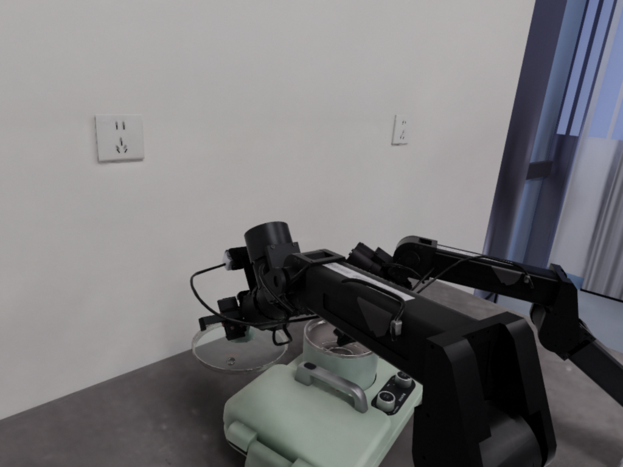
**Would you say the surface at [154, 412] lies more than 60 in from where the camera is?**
No

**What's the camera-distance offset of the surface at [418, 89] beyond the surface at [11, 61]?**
27.8 in

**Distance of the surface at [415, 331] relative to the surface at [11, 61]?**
28.1 in

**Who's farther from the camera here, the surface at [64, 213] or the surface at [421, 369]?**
The surface at [64, 213]

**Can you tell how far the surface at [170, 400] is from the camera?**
33.9 in

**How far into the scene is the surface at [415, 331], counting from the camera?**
12.6 in

